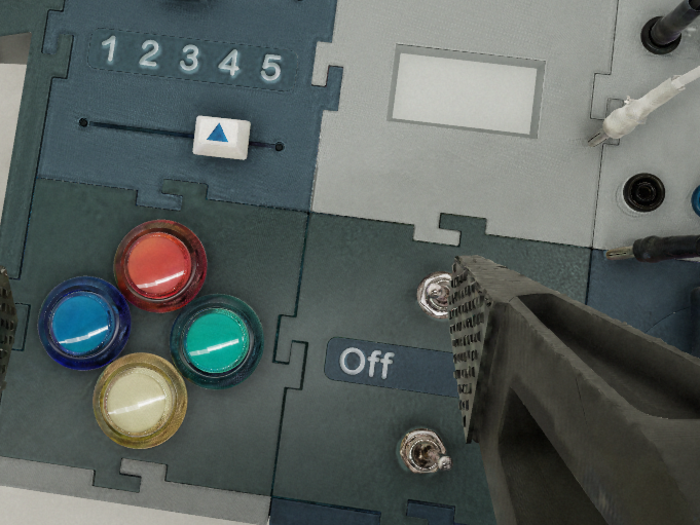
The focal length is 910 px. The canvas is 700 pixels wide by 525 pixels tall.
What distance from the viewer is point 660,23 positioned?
320 mm

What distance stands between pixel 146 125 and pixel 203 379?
0.307ft

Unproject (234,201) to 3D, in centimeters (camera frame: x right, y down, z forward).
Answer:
(-4.1, -2.2, 32.3)

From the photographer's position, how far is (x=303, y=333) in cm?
32.1

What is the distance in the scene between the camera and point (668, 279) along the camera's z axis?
0.33m

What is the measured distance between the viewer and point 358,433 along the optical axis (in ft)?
1.05

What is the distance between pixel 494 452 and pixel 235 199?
20.9 cm

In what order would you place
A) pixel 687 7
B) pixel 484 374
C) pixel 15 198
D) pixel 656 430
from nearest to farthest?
pixel 656 430 < pixel 484 374 < pixel 687 7 < pixel 15 198

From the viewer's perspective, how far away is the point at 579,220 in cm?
32.6

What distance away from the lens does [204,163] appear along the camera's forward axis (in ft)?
1.06

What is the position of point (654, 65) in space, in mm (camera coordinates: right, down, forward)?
(108, -70, 330)

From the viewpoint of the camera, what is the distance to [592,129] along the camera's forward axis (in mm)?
328

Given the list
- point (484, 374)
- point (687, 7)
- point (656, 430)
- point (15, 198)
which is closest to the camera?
point (656, 430)

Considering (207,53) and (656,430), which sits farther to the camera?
(207,53)

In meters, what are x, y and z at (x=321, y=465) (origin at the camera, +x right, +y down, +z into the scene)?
(-0.010, 0.071, 0.319)

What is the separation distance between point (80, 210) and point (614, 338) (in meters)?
0.24

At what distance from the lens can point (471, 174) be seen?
326 millimetres

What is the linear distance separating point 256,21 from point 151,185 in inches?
2.80

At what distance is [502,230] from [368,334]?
60 millimetres

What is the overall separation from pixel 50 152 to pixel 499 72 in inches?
6.49

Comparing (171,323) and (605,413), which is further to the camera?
(171,323)

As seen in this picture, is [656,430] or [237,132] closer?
[656,430]

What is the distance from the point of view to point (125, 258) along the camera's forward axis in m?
0.31
